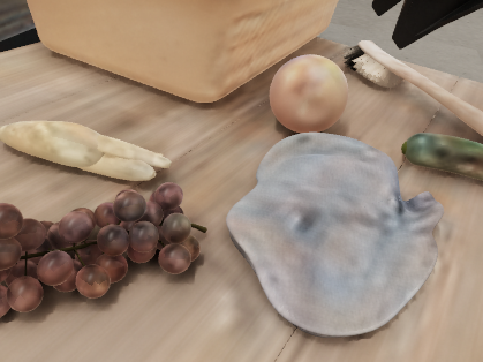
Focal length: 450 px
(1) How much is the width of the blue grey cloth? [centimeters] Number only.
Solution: 14.6
